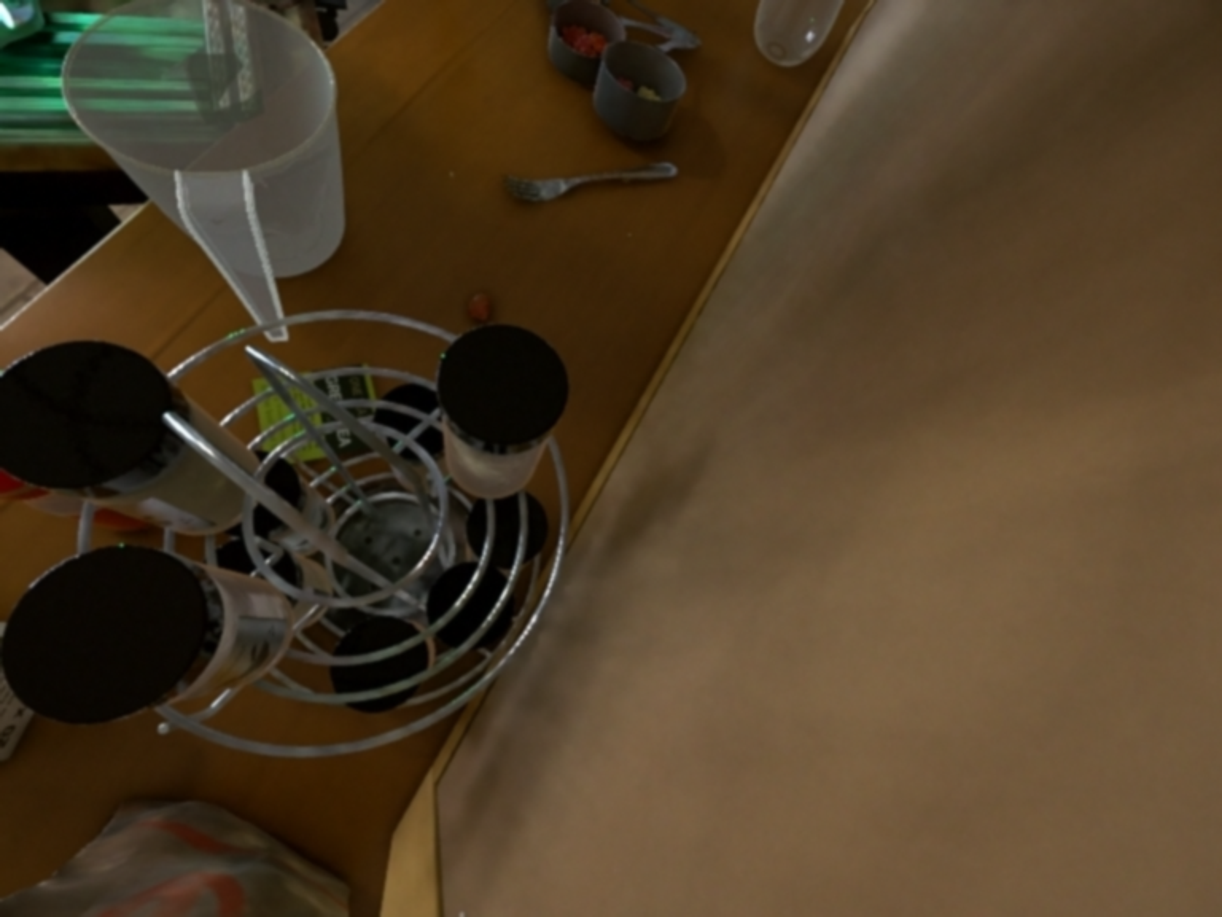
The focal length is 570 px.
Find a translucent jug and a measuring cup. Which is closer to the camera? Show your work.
Translucent jug: pixel (210, 134), depth ~ 40.3 cm
Measuring cup: pixel (618, 107), depth ~ 50.7 cm
Depths: 40.3 < 50.7
Answer: translucent jug
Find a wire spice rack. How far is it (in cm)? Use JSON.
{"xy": [384, 545], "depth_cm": 37.8}
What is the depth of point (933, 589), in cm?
7.7
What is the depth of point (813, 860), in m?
0.070
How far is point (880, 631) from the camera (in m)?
0.082
